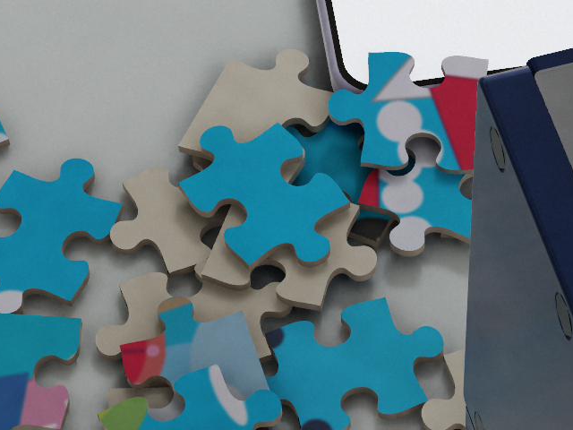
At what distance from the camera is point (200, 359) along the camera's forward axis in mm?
471

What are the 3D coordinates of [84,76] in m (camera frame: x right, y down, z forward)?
(-0.047, -0.032, 0.522)

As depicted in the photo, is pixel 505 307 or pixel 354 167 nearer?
pixel 505 307

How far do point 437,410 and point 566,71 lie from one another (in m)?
0.218

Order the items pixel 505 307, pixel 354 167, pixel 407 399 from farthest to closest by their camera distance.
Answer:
pixel 354 167 → pixel 407 399 → pixel 505 307

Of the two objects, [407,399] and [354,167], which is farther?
[354,167]

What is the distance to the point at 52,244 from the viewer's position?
1.615ft

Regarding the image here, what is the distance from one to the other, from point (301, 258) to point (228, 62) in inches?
2.31

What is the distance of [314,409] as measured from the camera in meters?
0.465

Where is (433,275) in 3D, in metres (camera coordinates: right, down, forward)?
(0.032, 0.013, 0.486)

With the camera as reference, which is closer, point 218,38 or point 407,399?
point 407,399

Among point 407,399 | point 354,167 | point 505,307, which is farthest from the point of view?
point 354,167

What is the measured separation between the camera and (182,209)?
0.496 m

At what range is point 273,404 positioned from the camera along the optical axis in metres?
0.461

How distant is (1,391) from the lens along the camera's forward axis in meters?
0.472

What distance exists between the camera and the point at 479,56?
50.6 cm

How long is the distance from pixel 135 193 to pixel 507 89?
0.254 metres

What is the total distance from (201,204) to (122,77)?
4.7cm

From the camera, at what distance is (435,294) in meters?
0.483

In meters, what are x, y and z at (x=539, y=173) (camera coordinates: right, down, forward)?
(0.028, -0.005, 0.245)

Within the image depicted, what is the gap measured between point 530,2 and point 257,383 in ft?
0.378

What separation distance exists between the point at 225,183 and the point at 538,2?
0.281 ft

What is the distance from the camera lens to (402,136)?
49.5cm
